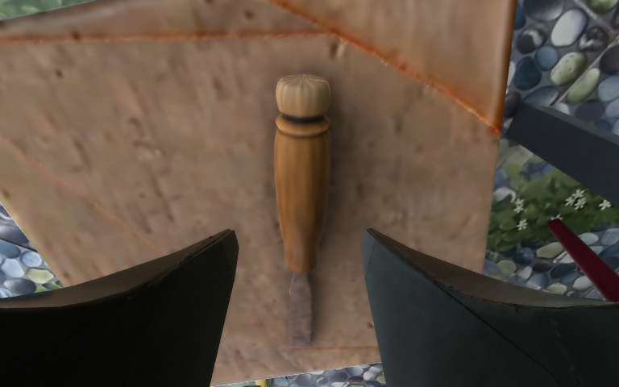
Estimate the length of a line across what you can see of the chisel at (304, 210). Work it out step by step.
Real size ~ 1.9 cm
Edge pixels: (278, 210), (325, 210)
Size in pixels = 325 - 278 = 47 px
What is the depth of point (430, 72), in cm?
12.0
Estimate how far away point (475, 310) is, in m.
0.047
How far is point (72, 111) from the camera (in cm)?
12.5
